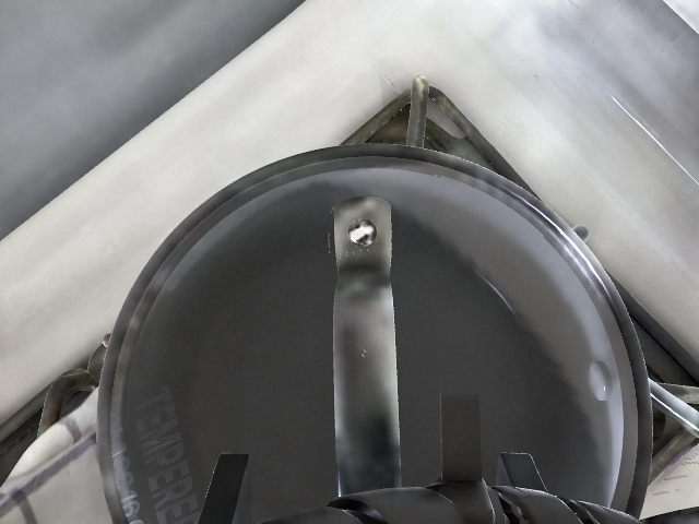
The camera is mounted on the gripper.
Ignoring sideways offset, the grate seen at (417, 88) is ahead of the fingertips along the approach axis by 19 cm.
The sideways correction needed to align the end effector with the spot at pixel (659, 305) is 15 cm to the right.
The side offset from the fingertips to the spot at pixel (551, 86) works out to 10 cm to the right.
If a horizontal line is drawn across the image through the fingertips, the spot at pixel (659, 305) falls above it.
